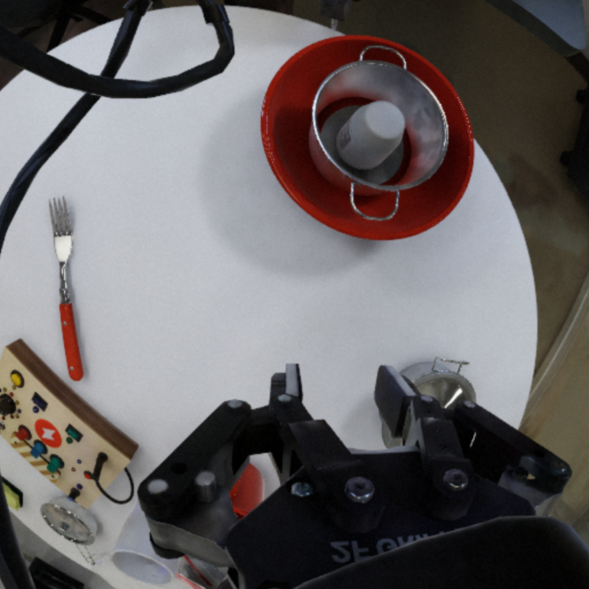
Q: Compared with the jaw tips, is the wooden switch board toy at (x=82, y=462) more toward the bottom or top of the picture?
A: bottom
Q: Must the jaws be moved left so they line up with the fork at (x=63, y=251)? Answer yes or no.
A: yes
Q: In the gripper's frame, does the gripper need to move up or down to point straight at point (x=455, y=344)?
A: down
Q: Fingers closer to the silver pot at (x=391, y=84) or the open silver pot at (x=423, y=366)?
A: open silver pot
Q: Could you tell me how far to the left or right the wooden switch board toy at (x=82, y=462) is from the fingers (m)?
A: 0.259 left
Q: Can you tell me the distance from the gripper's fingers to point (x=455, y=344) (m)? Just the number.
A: 0.197
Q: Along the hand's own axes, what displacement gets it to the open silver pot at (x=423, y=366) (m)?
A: 0.108 right, 0.041 down, 0.112 forward
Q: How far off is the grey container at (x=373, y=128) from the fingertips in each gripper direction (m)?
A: 0.028 right, 0.144 up, 0.045 forward
